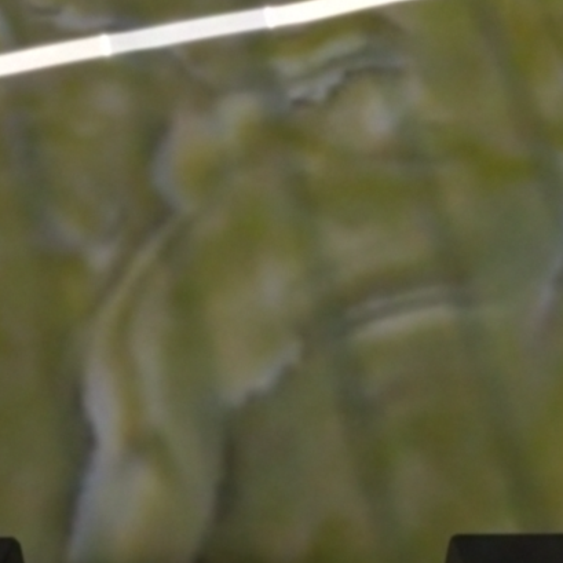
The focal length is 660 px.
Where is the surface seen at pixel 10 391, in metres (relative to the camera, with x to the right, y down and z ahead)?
(-0.079, 0.031, 0.192)

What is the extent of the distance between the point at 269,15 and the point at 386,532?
0.164 metres

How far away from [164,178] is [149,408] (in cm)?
7.0

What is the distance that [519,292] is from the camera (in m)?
0.204

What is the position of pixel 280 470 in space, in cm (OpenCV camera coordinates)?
(-0.1, 5.2, 19.3)

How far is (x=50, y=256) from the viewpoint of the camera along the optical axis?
19.9cm

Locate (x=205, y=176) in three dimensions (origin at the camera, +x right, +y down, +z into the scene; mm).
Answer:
(-24, -33, 205)

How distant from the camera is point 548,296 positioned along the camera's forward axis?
0.205 meters

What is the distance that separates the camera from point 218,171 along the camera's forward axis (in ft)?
0.676

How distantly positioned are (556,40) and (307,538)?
0.581ft

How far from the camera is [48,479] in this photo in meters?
0.189

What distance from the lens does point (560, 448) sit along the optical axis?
198 millimetres

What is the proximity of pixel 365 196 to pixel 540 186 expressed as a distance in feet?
0.184

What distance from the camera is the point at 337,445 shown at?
0.194 metres

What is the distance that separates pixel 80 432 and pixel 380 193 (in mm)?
114

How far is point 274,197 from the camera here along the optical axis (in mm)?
205

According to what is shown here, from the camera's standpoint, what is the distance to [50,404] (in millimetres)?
192

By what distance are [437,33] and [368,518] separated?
0.505 ft
